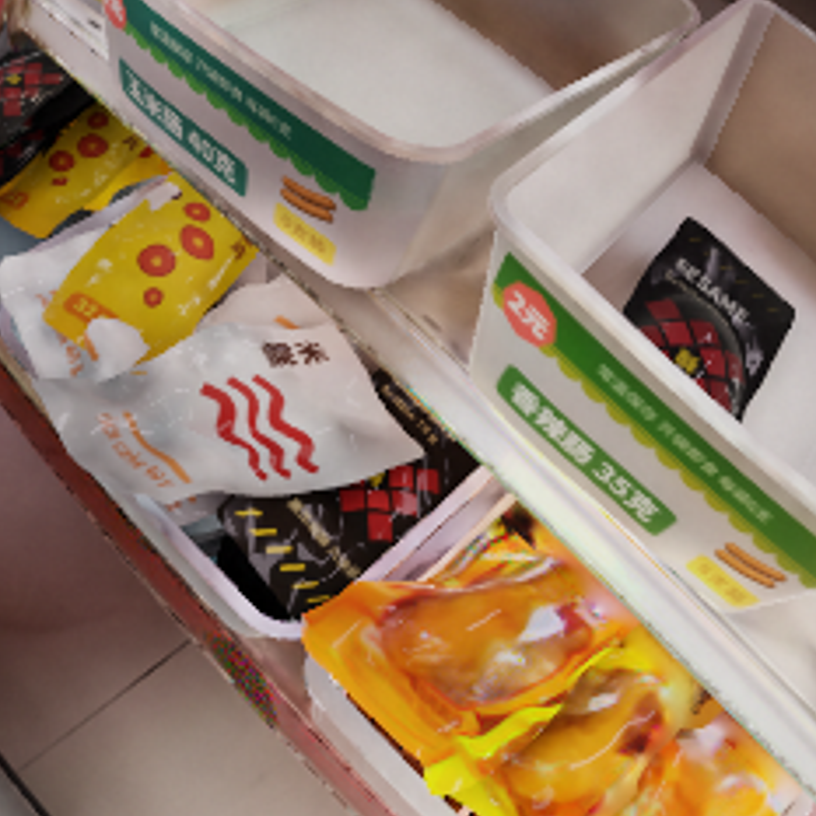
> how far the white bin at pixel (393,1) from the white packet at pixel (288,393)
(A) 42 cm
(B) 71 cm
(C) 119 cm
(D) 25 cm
D
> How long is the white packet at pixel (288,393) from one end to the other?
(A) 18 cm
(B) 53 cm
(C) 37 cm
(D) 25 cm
A
